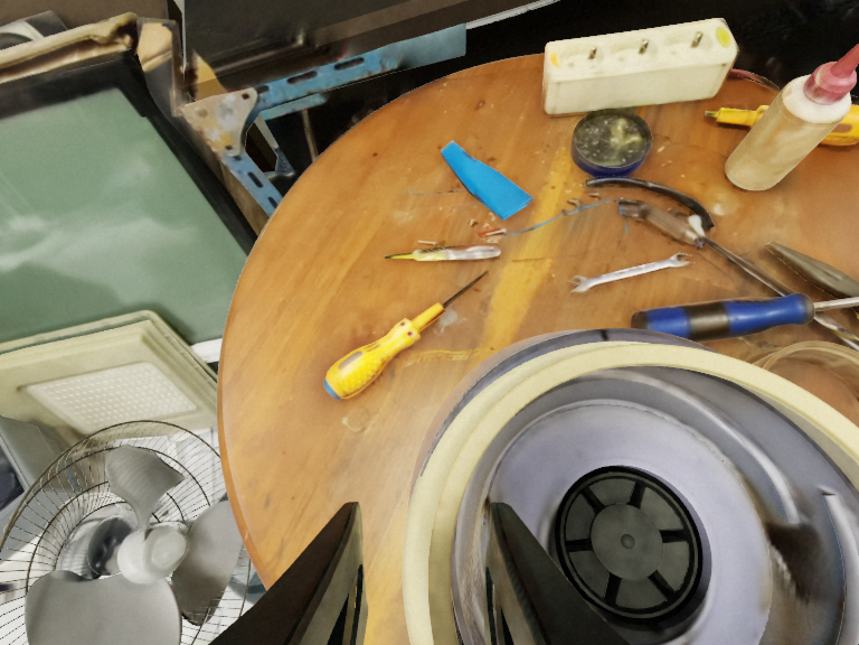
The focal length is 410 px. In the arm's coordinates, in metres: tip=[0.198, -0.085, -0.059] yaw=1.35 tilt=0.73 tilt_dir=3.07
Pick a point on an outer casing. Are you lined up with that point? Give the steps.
Outer casing: at (439, 493)
Spot straight below the gripper: (437, 517)
Gap right in the image: about 0.000 m
Gap up in the image: about 0.006 m
Image right, in the arm's axes = (cos(yaw), sin(yaw)) = (cos(1.35), sin(1.35)) = (0.219, 0.976)
Image up, in the arm's axes = (-sin(yaw), cos(yaw)) = (-0.976, 0.219)
Move = gap right * image right + gap up * image up = 0.000 * (0.219, 0.976) + 0.006 * (-0.976, 0.219) = (-0.006, 0.001) m
Goal = tip + move = (0.198, -0.085) + (-0.006, 0.001) = (0.192, -0.084) m
Length of the move = sqrt((-0.006)^2 + 0.001^2) = 0.006 m
Lined up (within 0.02 m)? 0.006 < 0.02, so yes
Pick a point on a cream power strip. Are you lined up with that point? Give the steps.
Cream power strip: at (685, 63)
Spot straight below the gripper: (437, 517)
Gap right in the image: about 0.203 m
Gap up in the image: about 0.342 m
Image right, in the arm's axes = (cos(yaw), sin(yaw)) = (cos(1.35), sin(1.35)) = (0.219, 0.976)
Image up, in the arm's axes = (-sin(yaw), cos(yaw)) = (-0.976, 0.219)
Move = gap right * image right + gap up * image up = 0.203 * (0.219, 0.976) + 0.342 * (-0.976, 0.219) = (-0.289, 0.273) m
Goal = tip + move = (0.198, -0.085) + (-0.289, 0.273) = (-0.091, 0.188) m
Length of the move = sqrt((-0.289)^2 + 0.273^2) = 0.398 m
Lined up (within 0.02 m)? 0.398 >= 0.02, so no
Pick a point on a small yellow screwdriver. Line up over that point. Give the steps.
Small yellow screwdriver: at (361, 362)
Spot straight below the gripper: (437, 517)
Gap right in the image: about -0.076 m
Gap up in the image: about 0.094 m
Image right, in the arm's axes = (cos(yaw), sin(yaw)) = (cos(1.35), sin(1.35)) = (0.219, 0.976)
Image up, in the arm's axes = (-sin(yaw), cos(yaw)) = (-0.976, 0.219)
Move = gap right * image right + gap up * image up = -0.076 * (0.219, 0.976) + 0.094 * (-0.976, 0.219) = (-0.108, -0.054) m
Goal = tip + move = (0.198, -0.085) + (-0.108, -0.054) = (0.090, -0.139) m
Length of the move = sqrt((-0.108)^2 + (-0.054)^2) = 0.121 m
Lined up already (within 0.02 m)? 0.121 >= 0.02, so no
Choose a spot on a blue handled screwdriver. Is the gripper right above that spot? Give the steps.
Blue handled screwdriver: at (714, 318)
Spot straight below the gripper: (437, 517)
Gap right in the image: about 0.175 m
Gap up in the image: about 0.111 m
Image right, in the arm's axes = (cos(yaw), sin(yaw)) = (cos(1.35), sin(1.35)) = (0.219, 0.976)
Image up, in the arm's axes = (-sin(yaw), cos(yaw)) = (-0.976, 0.219)
Move = gap right * image right + gap up * image up = 0.175 * (0.219, 0.976) + 0.111 * (-0.976, 0.219) = (-0.070, 0.195) m
Goal = tip + move = (0.198, -0.085) + (-0.070, 0.195) = (0.128, 0.110) m
Length of the move = sqrt((-0.070)^2 + 0.195^2) = 0.207 m
Lined up (within 0.02 m)? 0.207 >= 0.02, so no
